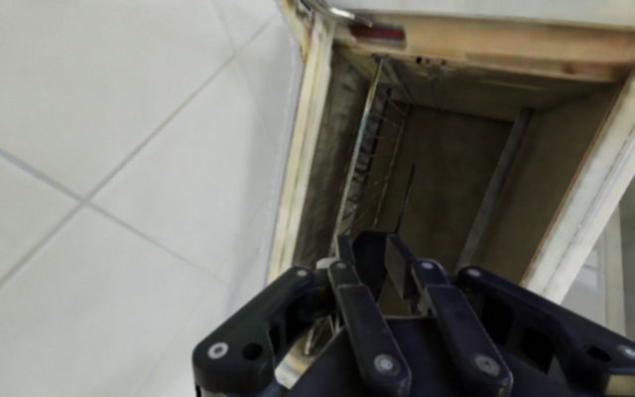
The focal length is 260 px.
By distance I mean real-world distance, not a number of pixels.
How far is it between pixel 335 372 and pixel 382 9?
177 mm

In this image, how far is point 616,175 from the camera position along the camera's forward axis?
4.93 inches

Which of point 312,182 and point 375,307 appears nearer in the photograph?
point 375,307

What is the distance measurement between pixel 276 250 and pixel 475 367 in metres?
0.160

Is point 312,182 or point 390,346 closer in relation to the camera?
point 390,346

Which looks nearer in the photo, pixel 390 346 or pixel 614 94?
pixel 390 346

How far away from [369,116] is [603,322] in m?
0.556

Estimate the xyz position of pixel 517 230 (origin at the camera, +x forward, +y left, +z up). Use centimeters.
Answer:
(18.9, -14.3, -2.3)

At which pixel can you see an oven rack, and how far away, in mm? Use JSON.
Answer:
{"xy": [354, 154], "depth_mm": 186}

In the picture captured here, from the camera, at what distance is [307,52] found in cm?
16.4

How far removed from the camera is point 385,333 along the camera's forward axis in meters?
0.077

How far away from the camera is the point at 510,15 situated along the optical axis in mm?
127

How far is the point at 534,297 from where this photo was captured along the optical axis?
0.326ft

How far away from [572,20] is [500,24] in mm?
28

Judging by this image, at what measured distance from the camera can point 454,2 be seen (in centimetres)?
13.5

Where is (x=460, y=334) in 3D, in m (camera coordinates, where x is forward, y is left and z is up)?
(0.077, -0.042, -0.040)

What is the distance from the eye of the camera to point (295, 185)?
0.654ft

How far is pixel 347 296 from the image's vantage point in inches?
3.70
